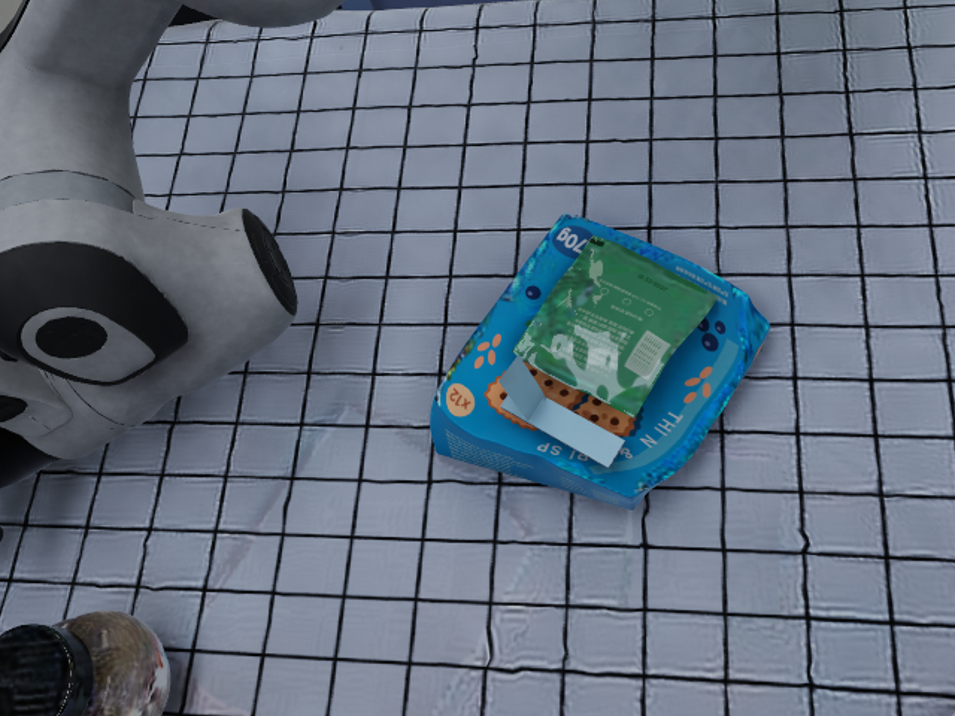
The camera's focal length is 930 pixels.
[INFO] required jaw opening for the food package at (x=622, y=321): 87 mm
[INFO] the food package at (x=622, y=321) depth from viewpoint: 569 mm
